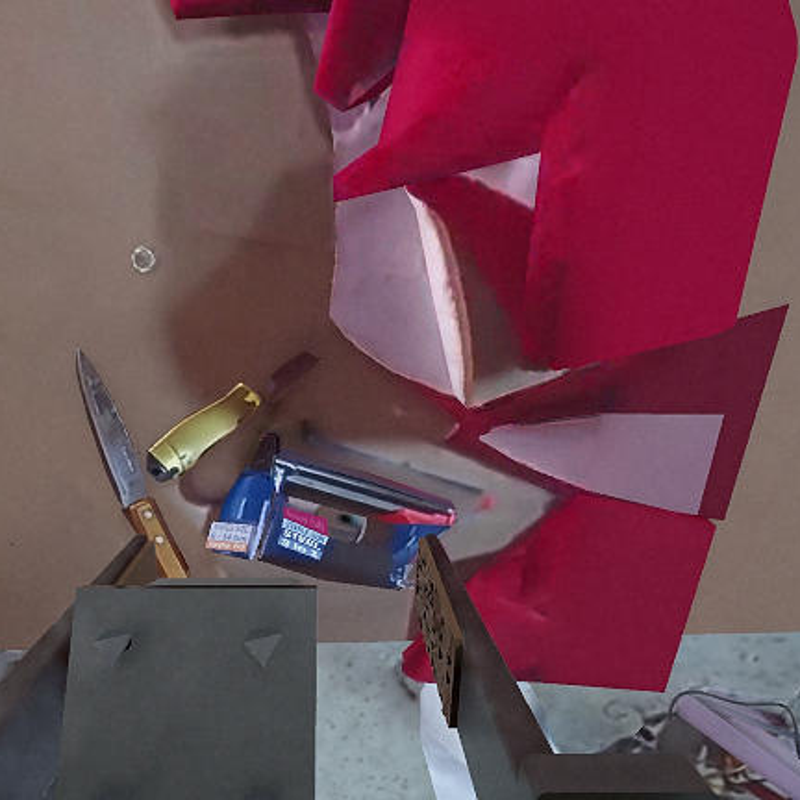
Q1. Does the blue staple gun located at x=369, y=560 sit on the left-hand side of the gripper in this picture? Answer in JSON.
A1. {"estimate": false}

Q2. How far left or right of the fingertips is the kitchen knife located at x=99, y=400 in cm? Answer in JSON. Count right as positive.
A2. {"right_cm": -22}

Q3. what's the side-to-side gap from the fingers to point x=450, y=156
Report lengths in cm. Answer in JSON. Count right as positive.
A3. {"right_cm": 11}

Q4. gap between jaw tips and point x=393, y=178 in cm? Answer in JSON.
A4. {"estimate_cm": 34}

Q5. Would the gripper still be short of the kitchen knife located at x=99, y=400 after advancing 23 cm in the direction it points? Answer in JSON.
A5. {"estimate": true}

